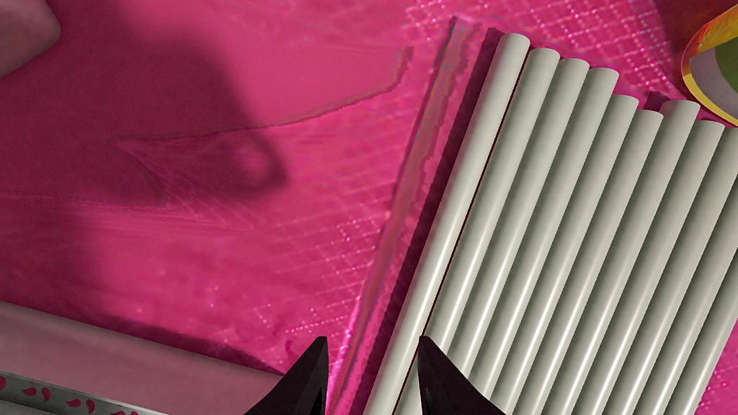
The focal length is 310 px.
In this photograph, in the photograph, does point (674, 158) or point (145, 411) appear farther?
point (674, 158)

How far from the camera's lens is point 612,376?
0.197 m

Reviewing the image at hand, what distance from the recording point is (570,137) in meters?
0.190

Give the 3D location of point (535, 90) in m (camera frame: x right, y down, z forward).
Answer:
(0.098, -0.069, 0.185)

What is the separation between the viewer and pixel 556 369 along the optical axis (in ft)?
0.648

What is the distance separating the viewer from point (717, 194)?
0.618ft

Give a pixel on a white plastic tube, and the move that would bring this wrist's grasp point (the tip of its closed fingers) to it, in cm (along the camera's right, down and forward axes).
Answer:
[489,104], offset (7.0, -10.8, 8.1)

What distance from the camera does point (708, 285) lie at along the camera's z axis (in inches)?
7.59

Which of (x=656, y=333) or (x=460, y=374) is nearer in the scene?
(x=460, y=374)

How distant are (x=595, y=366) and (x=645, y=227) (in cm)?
9.3

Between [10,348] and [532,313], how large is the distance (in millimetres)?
306

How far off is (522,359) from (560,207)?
9.8 centimetres

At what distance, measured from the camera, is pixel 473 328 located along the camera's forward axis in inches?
7.73

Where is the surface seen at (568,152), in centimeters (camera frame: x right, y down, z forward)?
(12.0, -3.3, 18.9)

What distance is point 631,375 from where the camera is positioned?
0.652 ft

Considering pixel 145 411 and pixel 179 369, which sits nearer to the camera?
pixel 145 411

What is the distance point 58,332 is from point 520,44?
335mm

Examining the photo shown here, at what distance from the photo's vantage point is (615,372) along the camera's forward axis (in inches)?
7.76
